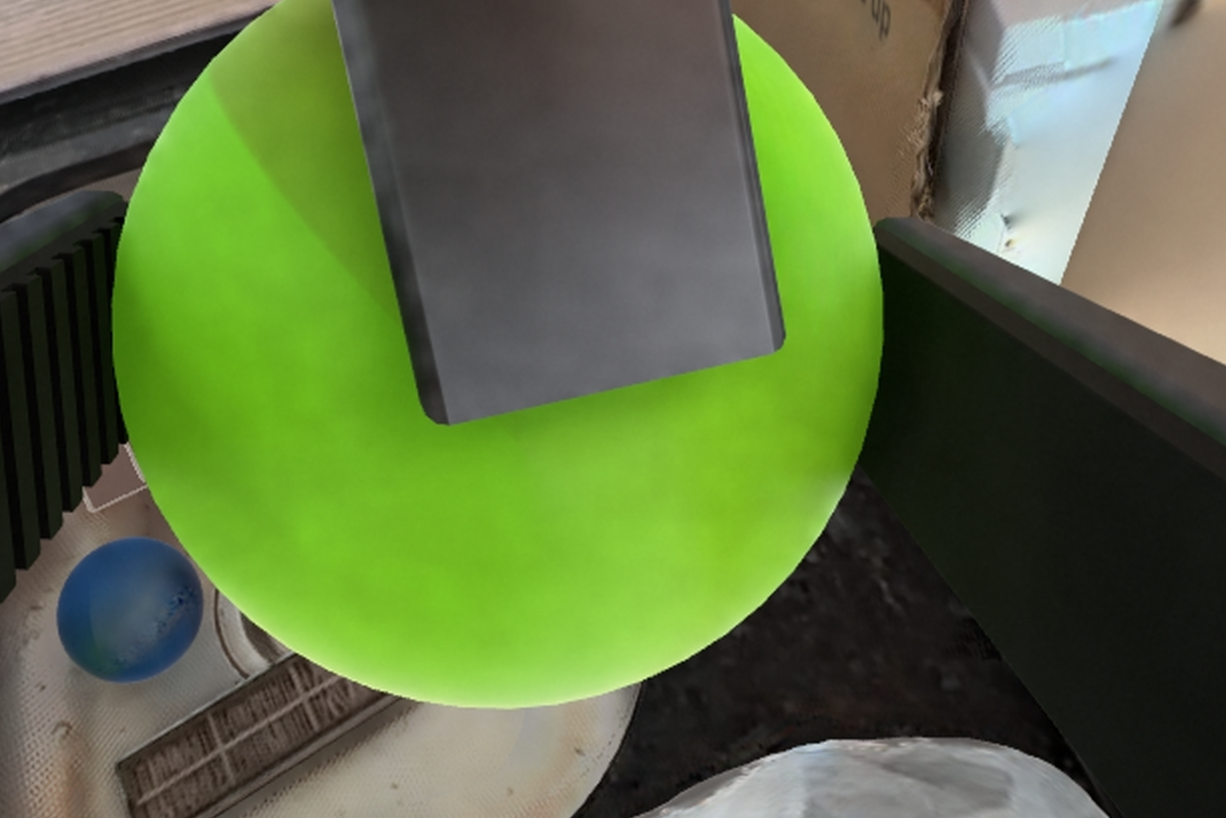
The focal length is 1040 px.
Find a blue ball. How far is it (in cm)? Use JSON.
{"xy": [117, 607], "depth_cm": 48.8}
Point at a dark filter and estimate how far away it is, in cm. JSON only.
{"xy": [201, 744], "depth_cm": 49.9}
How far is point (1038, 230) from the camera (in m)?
0.739
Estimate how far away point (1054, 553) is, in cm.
6.3
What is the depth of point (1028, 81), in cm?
62.0
